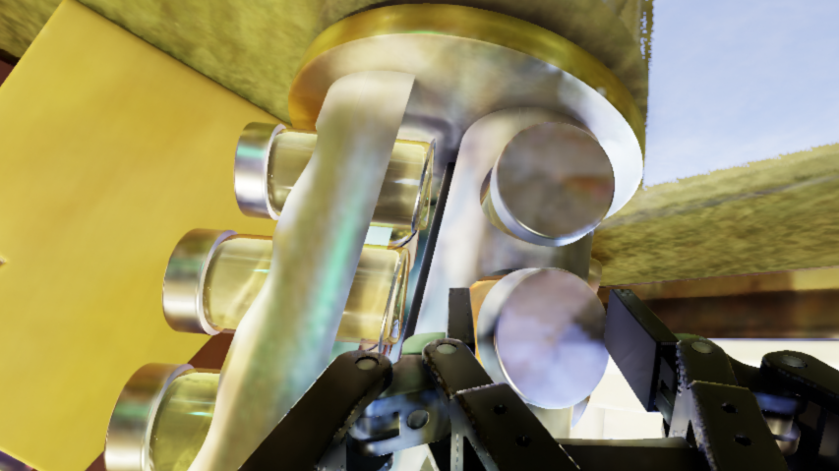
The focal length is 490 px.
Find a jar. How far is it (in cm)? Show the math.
Position in the image: (167, 445)
Edges: (155, 415), (207, 432)
Apparent size = sqrt((207 - 155)^2 + (432 - 415)^2) = 55 px
Real size ≈ 2.0 cm
Distance = focal length * real size / apparent size = 490 * 2.0 / 55 = 17.8 cm
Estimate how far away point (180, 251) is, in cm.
18.9
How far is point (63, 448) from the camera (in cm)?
21.7
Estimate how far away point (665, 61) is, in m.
0.211
